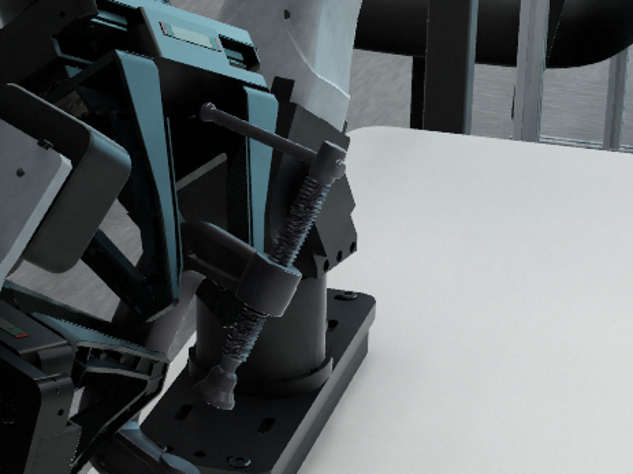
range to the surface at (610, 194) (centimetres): 124.0
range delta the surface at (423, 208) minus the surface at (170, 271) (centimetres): 60.3
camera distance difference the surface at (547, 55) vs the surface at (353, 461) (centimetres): 149.1
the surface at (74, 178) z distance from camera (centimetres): 53.9
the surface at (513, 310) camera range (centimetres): 107.2
